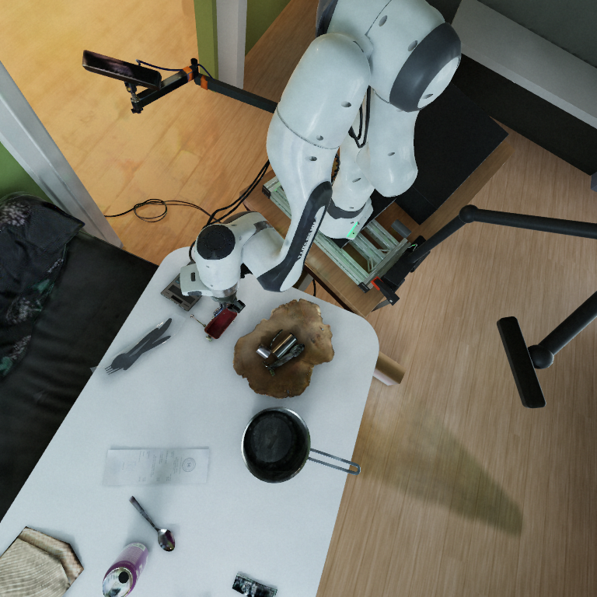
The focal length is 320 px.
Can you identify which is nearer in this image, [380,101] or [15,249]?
[380,101]

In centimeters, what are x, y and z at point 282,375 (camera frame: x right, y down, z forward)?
(-4.7, 22.4, 92.7)

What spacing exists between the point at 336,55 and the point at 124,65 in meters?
0.66

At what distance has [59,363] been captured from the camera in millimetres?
1024

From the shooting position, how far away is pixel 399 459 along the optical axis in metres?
1.67

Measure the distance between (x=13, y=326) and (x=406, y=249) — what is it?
1.32 m

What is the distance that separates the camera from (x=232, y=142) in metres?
2.08

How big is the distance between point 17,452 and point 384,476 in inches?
59.60

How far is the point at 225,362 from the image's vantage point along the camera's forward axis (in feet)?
3.04

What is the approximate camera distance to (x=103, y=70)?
763mm

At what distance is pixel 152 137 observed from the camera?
196.8 centimetres

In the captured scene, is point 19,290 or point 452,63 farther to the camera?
point 19,290

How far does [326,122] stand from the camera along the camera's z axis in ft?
1.40

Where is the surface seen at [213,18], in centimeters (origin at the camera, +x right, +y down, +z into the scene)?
(-47.6, -156.7, 177.0)

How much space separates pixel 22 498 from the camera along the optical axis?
73.9cm

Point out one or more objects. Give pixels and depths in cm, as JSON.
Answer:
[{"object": "purple soda can", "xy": [127, 575], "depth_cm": 64.4}, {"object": "silver pot", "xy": [277, 428], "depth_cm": 89.7}, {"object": "brown irregular tray", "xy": [247, 359], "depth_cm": 91.7}, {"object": "white paper", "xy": [152, 471], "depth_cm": 80.6}, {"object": "black silver strip", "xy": [249, 588], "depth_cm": 77.0}]

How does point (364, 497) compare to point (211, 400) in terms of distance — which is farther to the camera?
point (364, 497)

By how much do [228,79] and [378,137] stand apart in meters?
1.95
